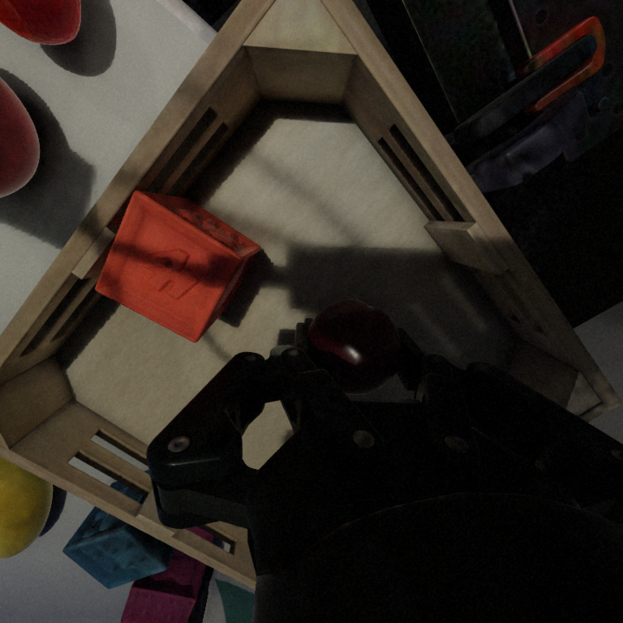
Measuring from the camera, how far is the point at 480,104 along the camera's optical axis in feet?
0.61

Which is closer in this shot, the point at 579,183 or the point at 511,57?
the point at 511,57

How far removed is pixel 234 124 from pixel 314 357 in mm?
133

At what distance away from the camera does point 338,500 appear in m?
0.06

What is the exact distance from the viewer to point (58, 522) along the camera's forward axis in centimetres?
25.8

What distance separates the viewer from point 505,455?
75 millimetres

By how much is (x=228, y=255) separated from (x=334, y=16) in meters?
0.10

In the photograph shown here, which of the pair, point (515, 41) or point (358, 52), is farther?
point (515, 41)

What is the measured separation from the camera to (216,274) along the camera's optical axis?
0.13 m

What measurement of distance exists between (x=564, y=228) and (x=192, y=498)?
0.30m

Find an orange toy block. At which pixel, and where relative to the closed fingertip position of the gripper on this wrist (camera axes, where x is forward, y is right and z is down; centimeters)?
(162,247), offset (-4.8, -9.3, -4.6)

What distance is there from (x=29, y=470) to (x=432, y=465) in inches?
9.42

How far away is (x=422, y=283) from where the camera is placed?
183 millimetres

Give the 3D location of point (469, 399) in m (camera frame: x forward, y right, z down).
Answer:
(0.117, 0.070, 0.039)

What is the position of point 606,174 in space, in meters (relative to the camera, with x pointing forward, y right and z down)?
(0.204, 0.227, -0.105)

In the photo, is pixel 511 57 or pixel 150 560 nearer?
pixel 511 57

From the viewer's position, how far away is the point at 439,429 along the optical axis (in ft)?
0.25

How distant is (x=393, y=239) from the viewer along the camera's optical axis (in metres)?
0.17
